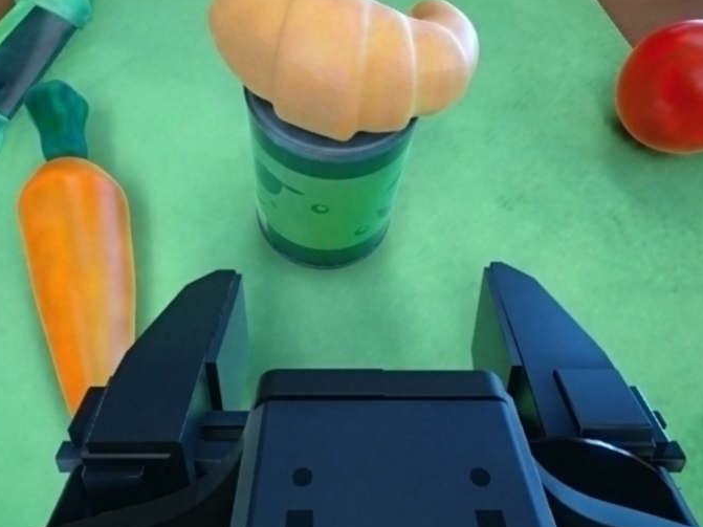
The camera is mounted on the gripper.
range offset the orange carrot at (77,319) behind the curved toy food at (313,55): 3.4 cm
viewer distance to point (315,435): 5.5 cm
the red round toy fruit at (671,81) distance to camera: 19.0 cm
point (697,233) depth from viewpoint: 20.8 cm
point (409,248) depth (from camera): 19.5 cm
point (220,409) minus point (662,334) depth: -8.6 cm
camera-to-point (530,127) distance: 22.3 cm
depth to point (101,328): 15.1 cm
